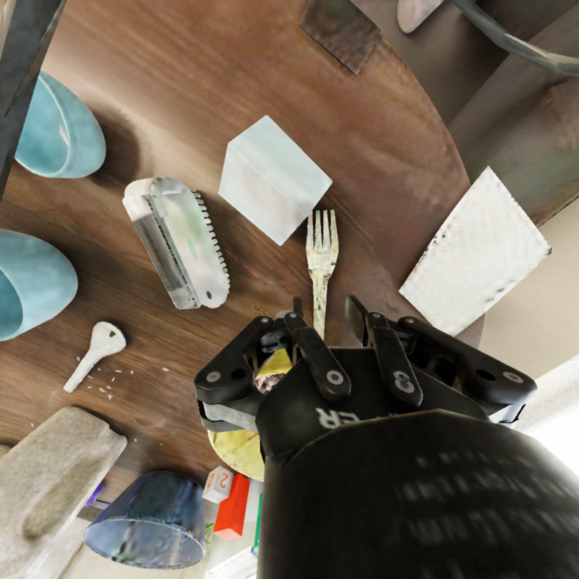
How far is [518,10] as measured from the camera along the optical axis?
0.551 m

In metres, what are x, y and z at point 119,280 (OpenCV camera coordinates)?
(-0.176, -0.010, 0.194)

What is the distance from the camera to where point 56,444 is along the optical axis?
0.225 meters

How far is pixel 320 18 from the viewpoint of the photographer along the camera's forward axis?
0.125 meters

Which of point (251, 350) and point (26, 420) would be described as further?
point (26, 420)

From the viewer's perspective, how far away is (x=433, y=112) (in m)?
0.143

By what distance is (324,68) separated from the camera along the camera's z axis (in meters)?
0.135

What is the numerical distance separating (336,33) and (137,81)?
5.74 inches

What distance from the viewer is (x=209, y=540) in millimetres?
1126

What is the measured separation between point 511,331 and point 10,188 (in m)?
1.085

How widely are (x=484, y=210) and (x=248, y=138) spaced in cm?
20.7

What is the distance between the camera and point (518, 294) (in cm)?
65.4

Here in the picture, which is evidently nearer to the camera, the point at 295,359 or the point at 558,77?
the point at 295,359

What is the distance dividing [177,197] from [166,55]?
0.096 m

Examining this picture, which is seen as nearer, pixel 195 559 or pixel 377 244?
pixel 377 244

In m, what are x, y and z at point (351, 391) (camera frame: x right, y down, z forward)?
(0.024, 0.039, 0.072)

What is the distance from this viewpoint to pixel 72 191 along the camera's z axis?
0.164 m
